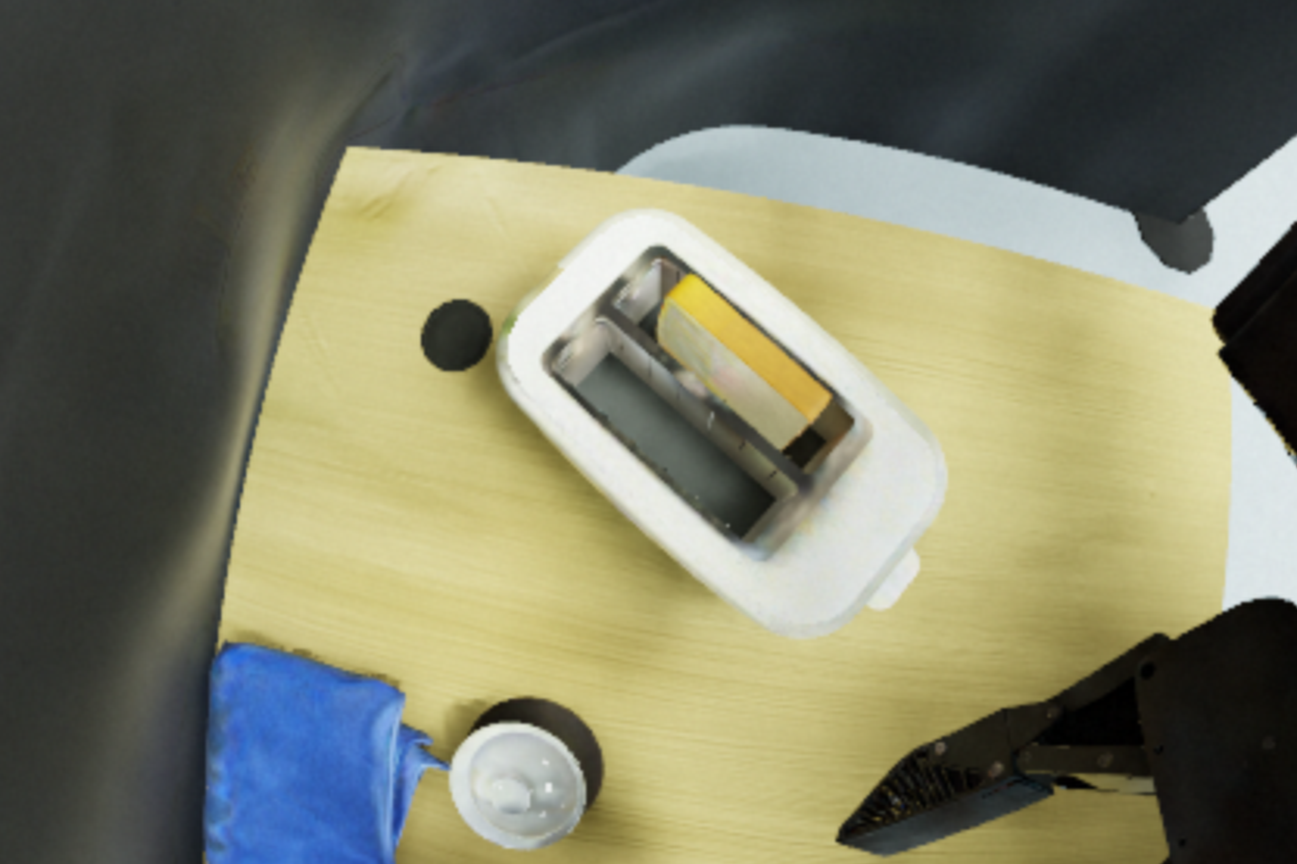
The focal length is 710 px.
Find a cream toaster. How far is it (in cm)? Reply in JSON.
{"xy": [830, 497], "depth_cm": 32.9}
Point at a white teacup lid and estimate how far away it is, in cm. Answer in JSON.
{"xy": [522, 800], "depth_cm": 37.4}
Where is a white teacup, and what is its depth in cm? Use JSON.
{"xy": [456, 771], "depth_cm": 39.4}
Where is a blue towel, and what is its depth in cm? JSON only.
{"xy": [282, 718], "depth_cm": 40.6}
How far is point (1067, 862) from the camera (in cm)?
43.1
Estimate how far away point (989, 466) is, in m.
0.502
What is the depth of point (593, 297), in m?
0.348
